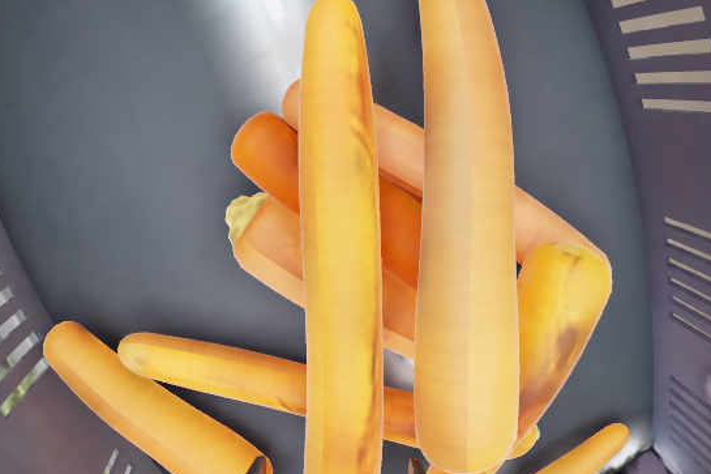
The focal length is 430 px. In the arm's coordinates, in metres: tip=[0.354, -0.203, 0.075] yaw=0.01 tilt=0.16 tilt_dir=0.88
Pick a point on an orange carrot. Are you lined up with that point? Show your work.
Orange carrot: pixel (356, 347)
Spot straight below the gripper: (328, 387)
Offset right in the image ~ 0.010 m
Offset up in the image ~ 0.018 m
Image right, in the arm's axes = (cos(yaw), sin(yaw)) = (cos(0.01), sin(0.01)) = (1.000, 0.010)
Image up, in the arm's axes = (-sin(yaw), cos(yaw)) = (-0.010, 1.000)
Move = offset right * image right + offset up * image up = 0.010 * (1.000, 0.010) + 0.018 * (-0.010, 1.000) = (0.010, 0.018) m
Target = tip + move = (0.354, -0.203) + (0.010, 0.018) = (0.364, -0.185) m
Length of the move = sqrt(0.010**2 + 0.018**2) = 0.021 m
Lined up (within 0.02 m)? 0.021 >= 0.02, so no
